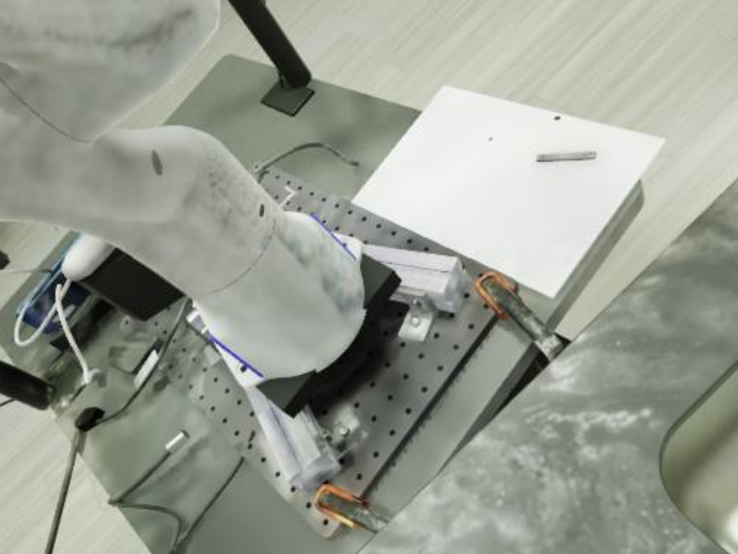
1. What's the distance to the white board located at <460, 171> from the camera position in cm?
about 74.0 centimetres
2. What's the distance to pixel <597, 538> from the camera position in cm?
about 38.4 centimetres
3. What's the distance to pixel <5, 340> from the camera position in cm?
about 98.7 centimetres
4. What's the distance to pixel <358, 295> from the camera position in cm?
about 60.6 centimetres
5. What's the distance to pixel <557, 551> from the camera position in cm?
about 39.0 centimetres
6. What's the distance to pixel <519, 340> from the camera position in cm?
about 60.2 centimetres
